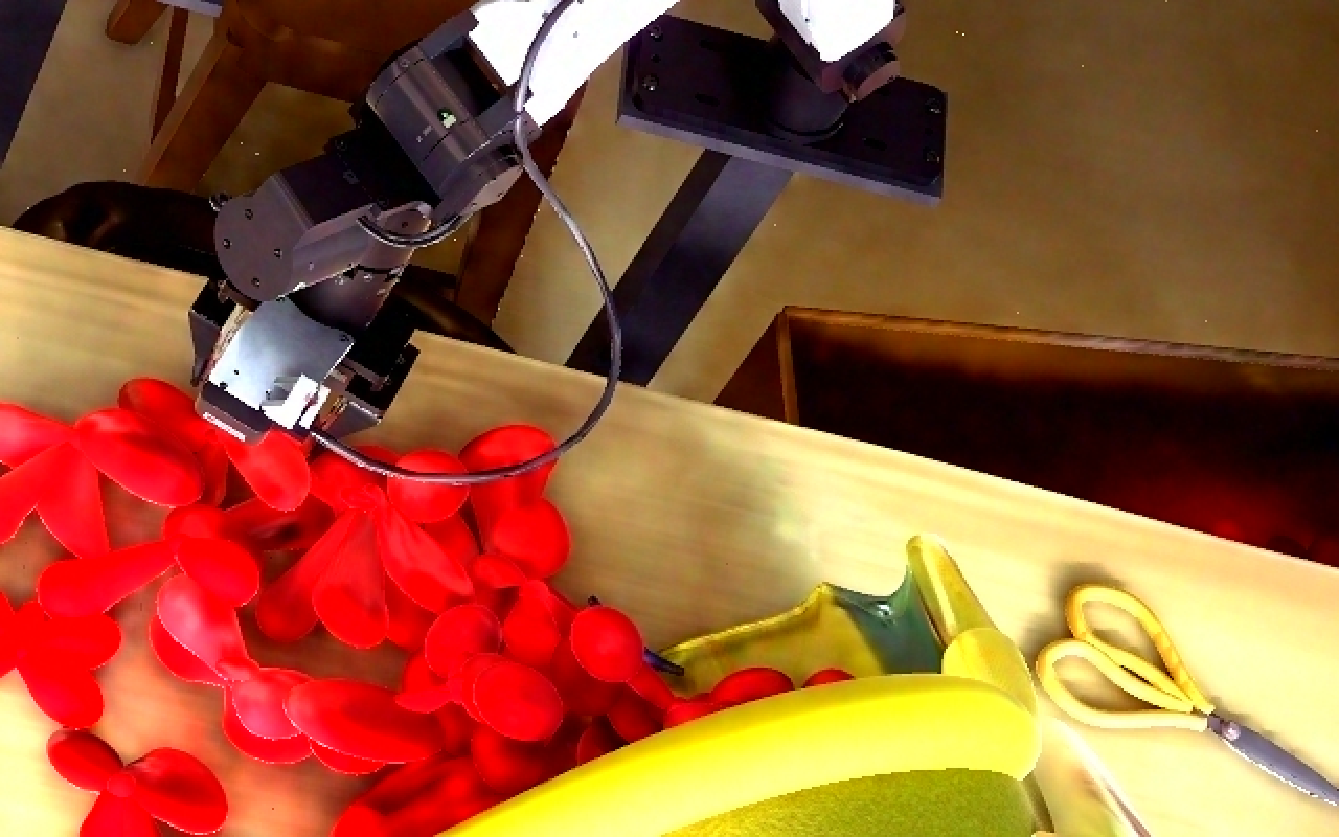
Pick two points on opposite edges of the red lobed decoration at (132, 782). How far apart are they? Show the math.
True size ≈ 7.9 cm
Edges: (71, 782), (219, 782)
Size in pixels = 219 − 71 = 148 px
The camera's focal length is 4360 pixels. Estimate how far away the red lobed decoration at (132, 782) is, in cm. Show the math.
Distance from the camera = focal length × true size / size in pixels = 4360 × 7.9 / 148 = 232.7 cm
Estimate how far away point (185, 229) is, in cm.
274.7
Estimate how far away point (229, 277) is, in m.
2.28
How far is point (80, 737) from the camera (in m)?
2.33
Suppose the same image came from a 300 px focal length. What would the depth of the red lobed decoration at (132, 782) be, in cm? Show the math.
Distance from the camera = focal length × true size / size in pixels = 300 × 7.9 / 148 = 16.0 cm
